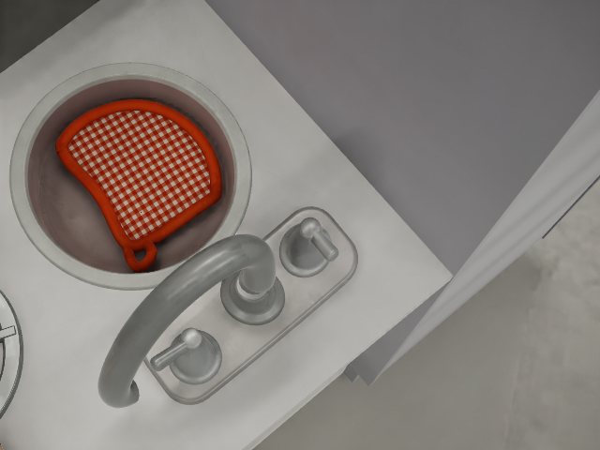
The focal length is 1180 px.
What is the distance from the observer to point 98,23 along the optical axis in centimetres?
82.7

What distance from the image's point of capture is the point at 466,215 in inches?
27.96

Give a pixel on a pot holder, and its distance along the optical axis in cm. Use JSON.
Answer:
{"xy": [114, 156], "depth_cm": 82.1}

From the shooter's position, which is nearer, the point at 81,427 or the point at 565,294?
the point at 81,427

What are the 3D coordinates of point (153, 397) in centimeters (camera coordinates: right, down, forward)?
(-9.3, 11.0, 74.7)

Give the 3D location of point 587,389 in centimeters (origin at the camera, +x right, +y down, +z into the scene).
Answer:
(30.2, 17.3, 123.5)

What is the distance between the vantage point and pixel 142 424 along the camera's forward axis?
2.432ft

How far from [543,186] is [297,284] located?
17.0 cm

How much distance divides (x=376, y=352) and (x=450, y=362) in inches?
7.41

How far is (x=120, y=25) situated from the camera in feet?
2.71

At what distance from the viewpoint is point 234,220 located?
78.7 cm

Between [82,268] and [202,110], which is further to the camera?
[202,110]

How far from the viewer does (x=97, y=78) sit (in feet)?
2.66

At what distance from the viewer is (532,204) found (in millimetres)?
795

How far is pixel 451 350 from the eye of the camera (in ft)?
4.05

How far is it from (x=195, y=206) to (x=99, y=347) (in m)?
0.12

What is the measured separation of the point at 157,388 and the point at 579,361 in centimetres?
63.0

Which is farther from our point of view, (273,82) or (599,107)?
(273,82)
